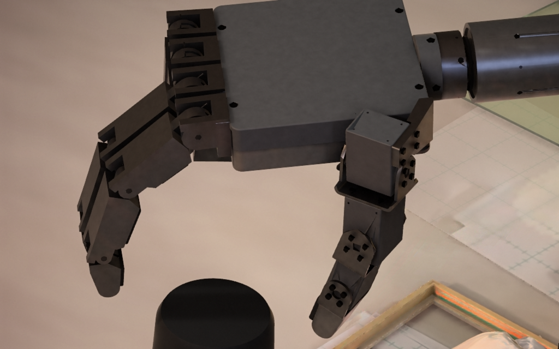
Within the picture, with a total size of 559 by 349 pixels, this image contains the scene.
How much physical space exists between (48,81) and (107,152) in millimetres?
927

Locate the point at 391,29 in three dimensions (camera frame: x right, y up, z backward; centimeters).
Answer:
(6.9, 9.0, -129.4)

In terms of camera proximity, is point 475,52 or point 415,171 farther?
point 415,171

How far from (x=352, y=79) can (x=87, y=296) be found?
68.7 cm

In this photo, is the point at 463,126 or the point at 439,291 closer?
the point at 439,291

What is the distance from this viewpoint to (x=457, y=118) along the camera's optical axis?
218.2 cm

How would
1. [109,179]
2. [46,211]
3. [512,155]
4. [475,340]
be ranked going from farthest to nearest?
1. [512,155]
2. [46,211]
3. [475,340]
4. [109,179]

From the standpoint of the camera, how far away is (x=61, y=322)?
6.086 feet

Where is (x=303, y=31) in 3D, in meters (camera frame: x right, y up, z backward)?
(0.015, 0.089, -1.295)

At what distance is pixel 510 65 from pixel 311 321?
2.145 ft

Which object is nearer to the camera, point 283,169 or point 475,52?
point 475,52

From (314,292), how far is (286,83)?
0.68m

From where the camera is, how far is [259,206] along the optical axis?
2.02m

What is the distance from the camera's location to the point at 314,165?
6.862 feet

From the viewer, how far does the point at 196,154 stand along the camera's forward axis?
1.32m

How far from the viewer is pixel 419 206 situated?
2.04m

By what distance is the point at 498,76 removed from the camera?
1271 mm

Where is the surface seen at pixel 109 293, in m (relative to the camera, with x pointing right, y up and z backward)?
(-0.107, -0.074, -1.307)

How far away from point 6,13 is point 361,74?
1.10 meters

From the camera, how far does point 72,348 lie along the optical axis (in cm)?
182.6

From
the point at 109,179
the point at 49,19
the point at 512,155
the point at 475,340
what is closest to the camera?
the point at 109,179

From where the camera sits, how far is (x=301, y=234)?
6.538 feet

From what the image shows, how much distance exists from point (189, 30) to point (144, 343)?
59.7 cm
